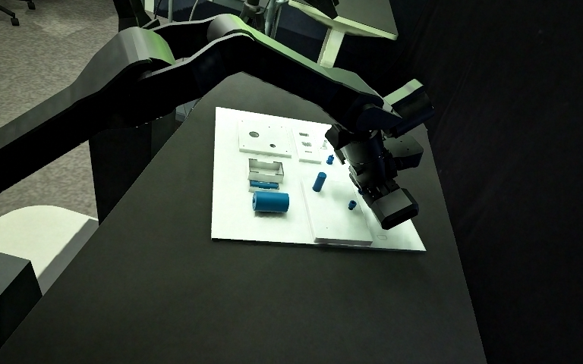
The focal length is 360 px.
1. What's the camera's distance to the large blue cylinder at x=263, y=199 (centimeters)? Number only.
59.5
2. Say the depth of pixel x=291, y=299. Give it in centimeters. Number only.
51.1
3. Of pixel x=2, y=238 and pixel x=374, y=106, which sits deeper in the scene?
pixel x=2, y=238
4. From the camera, how far is pixel x=247, y=123 (centimeters)? Number only.
79.2
5. What distance separates pixel x=241, y=36 from the camera (centimeters)? Number only.
31.6
6. For my depth test, please say which of pixel x=138, y=256 and pixel x=178, y=57 is the farther object.
pixel x=138, y=256
7. Give me the direct distance from the large blue cylinder at x=263, y=199 to pixel x=2, y=238. Give it in centimeters. Number only.
94.6
